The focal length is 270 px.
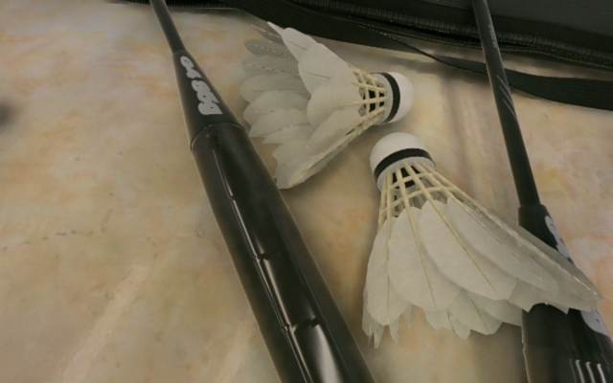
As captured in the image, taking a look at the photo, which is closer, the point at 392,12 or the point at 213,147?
the point at 213,147

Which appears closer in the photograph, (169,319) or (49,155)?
(169,319)

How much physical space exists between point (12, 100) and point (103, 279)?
11.3cm

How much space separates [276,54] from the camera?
0.398ft

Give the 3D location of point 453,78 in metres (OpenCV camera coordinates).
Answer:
(0.101, -0.077, 0.183)

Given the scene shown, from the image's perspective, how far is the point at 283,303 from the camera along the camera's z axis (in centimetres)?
7.8

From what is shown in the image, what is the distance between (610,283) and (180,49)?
9.06 inches

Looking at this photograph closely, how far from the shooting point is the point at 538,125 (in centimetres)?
17.0

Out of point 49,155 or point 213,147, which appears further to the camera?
point 49,155

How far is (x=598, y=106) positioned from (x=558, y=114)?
1.24 inches

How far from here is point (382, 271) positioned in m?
0.08

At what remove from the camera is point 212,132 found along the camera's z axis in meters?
0.10

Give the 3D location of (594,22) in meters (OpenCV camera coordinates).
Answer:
(0.199, -0.117, 0.184)

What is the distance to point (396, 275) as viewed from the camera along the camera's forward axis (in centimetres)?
7.6

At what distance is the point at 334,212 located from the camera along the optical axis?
0.417 feet

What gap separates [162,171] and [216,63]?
8.0cm

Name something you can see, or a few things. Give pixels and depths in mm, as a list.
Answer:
- black badminton racket (268, 270): 81 mm
- white shuttlecock (432, 275): 70 mm

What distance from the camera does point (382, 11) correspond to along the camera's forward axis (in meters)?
0.18
